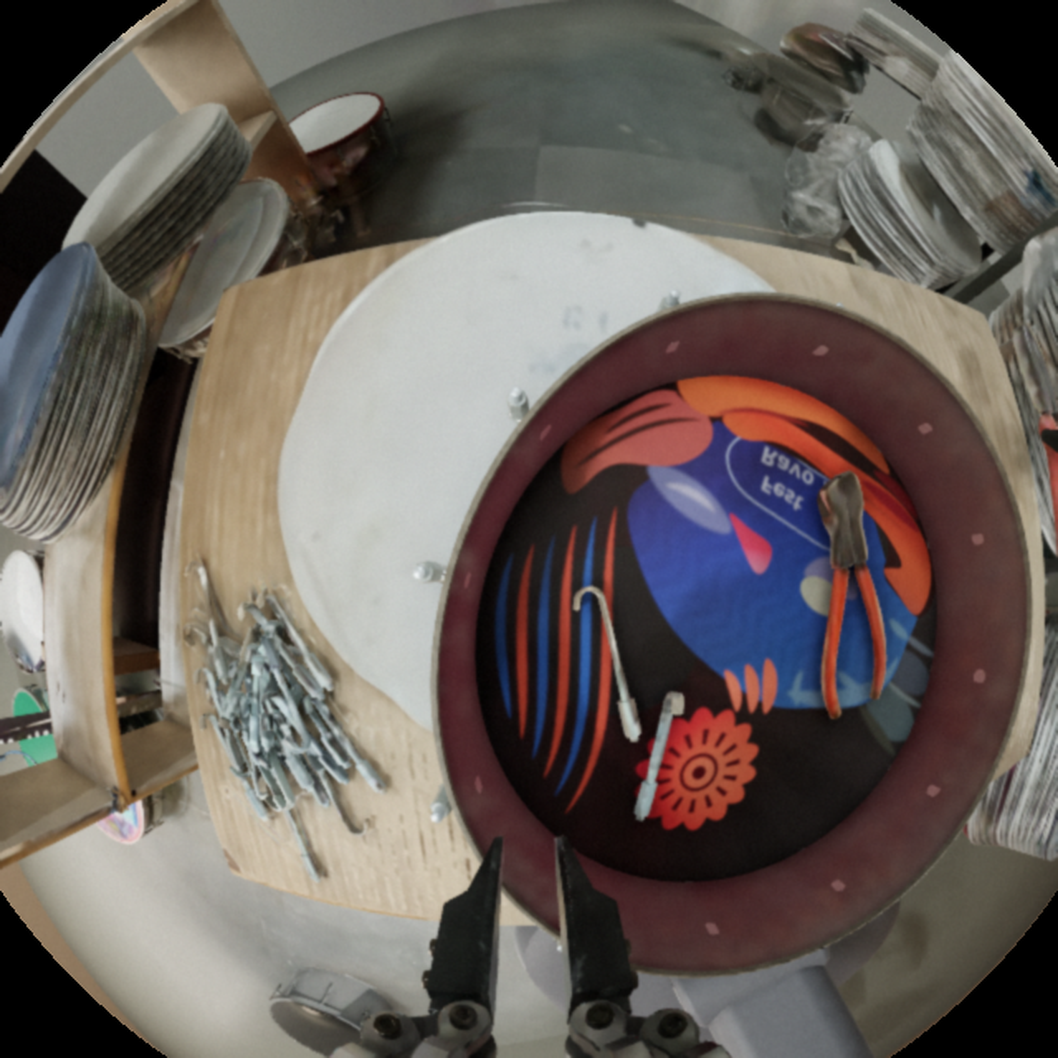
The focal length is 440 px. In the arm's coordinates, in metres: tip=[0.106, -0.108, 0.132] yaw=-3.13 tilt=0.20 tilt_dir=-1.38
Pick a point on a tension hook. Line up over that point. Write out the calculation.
Tension hook: at (219, 653)
Where the gripper would land: (536, 736)
Offset right in the picture ~ -0.191 m
Offset up in the picture ~ 0.032 m
Picture right, in the arm's axes = (cos(yaw), sin(yaw)) = (cos(-3.13), sin(-3.13)) = (-1.000, -0.012)
Picture up, in the arm's axes = (-sin(yaw), cos(yaw)) = (0.012, -1.000)
Move = offset right * picture right + offset up * picture up = -0.191 * (-1.000, -0.012) + 0.032 * (0.012, -1.000) = (0.191, -0.030) m
Target = tip + move = (0.106, -0.108) + (0.191, -0.030) = (0.297, -0.138) m
Length of the move = sqrt(0.191**2 + (-0.030)**2) = 0.193 m
Lined up already (within 0.02 m)? 0.193 >= 0.02, so no
